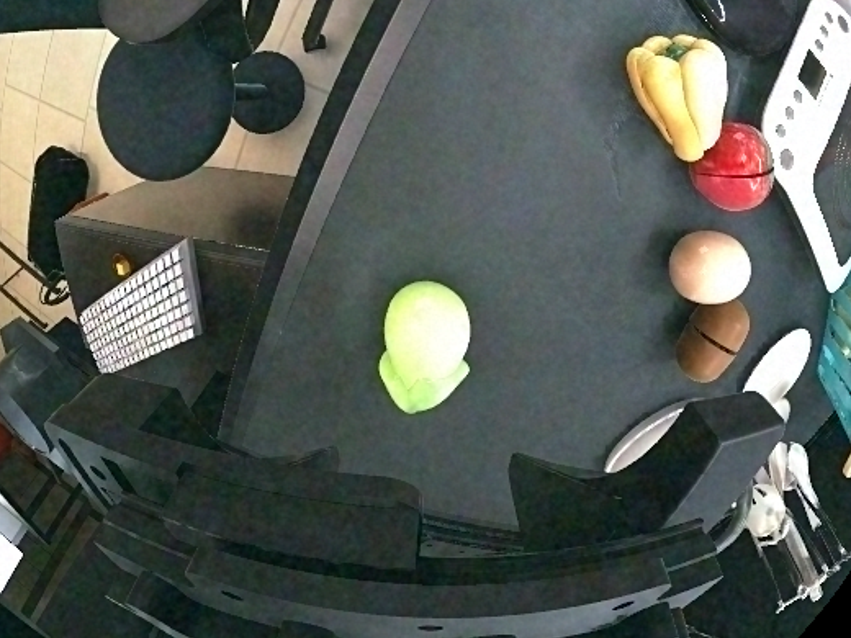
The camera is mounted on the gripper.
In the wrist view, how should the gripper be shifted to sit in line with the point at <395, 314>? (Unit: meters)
Left: 0.017m and up: 0.042m

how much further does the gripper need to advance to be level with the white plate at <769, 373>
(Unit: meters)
0.092m

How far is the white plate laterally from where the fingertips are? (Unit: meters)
Right: 0.331m

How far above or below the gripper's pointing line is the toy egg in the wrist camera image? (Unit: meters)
Up: 0.069m

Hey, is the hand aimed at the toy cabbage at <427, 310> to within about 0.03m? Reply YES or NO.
NO

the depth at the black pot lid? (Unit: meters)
0.110m

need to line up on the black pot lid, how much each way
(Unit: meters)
Right: 0.172m and up: 0.215m

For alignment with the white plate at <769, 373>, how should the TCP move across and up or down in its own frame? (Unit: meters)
Right: 0.331m and down: 0.045m

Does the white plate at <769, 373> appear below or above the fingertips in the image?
Above

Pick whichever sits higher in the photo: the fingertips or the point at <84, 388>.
The point at <84, 388>

